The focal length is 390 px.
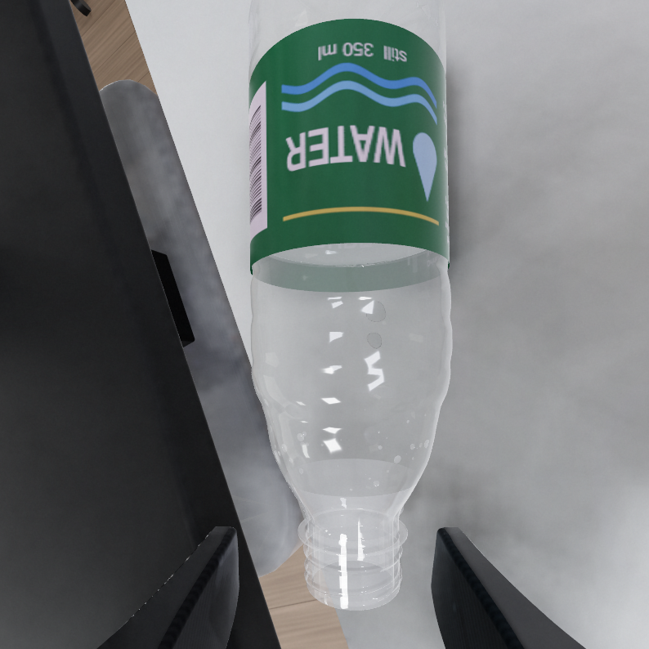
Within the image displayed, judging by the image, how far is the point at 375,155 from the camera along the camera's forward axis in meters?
0.094

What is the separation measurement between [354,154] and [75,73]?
16.1 centimetres

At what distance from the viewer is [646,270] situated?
0.378 feet

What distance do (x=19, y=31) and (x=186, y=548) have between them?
0.226m

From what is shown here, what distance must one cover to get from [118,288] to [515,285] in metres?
0.140

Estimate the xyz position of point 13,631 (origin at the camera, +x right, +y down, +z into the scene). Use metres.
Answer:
(-0.131, 0.130, 0.152)

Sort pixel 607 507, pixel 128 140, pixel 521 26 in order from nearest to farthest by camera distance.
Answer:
pixel 607 507, pixel 521 26, pixel 128 140

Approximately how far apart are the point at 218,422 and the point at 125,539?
4.89 inches

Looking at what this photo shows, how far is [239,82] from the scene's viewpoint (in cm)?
18.2

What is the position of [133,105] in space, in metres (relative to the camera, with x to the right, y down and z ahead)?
(-0.146, -0.166, 0.314)

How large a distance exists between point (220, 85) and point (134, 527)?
0.190m

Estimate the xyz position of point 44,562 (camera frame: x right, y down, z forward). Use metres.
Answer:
(-0.113, 0.096, 0.148)

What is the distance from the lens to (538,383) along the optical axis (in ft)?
0.402

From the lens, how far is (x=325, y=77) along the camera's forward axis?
0.096 metres

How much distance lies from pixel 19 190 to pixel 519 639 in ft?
0.746

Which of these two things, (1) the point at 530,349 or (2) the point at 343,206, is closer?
(2) the point at 343,206

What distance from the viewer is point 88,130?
0.170m

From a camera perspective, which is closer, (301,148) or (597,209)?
(301,148)

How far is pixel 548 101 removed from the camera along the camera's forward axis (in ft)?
0.430

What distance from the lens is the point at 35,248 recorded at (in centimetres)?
16.5

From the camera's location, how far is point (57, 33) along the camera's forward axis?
0.183 meters

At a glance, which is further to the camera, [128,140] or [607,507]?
[128,140]

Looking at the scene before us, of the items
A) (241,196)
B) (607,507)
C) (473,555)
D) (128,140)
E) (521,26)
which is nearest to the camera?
(473,555)
